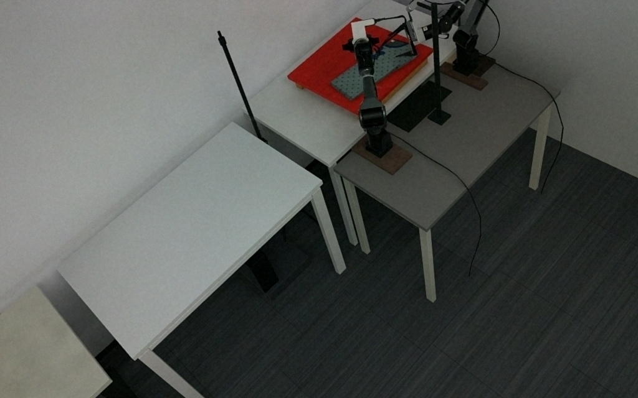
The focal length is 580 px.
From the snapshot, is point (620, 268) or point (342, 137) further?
point (620, 268)

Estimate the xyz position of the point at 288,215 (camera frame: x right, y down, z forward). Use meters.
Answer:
(-0.125, 0.067, 2.356)

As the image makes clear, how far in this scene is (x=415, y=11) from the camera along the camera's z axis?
2943mm

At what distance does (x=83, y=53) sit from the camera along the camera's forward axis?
82.19 inches

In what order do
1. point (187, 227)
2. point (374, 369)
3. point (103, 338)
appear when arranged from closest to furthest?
point (187, 227) → point (374, 369) → point (103, 338)

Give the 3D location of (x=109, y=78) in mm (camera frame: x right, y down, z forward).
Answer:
(-799, -462, 2208)

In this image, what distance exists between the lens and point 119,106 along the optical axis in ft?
7.56

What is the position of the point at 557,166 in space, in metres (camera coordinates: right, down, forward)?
(1.276, -0.175, 3.103)

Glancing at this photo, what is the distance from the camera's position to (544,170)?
3.10 m

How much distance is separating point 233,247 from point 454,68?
1297 mm

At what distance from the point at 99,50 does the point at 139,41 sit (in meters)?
0.16

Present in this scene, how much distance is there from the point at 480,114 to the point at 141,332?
64.69 inches

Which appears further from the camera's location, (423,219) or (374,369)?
(374,369)

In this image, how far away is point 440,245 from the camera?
2.96 metres

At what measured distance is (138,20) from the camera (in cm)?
217.3

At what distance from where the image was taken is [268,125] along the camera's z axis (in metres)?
2.67

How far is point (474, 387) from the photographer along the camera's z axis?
2513 mm

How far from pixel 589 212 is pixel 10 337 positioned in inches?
105.51

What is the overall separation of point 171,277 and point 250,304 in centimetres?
77.9

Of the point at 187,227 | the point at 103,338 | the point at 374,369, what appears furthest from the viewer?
the point at 103,338

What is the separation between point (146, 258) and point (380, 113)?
1105 millimetres

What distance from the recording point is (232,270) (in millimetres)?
2292
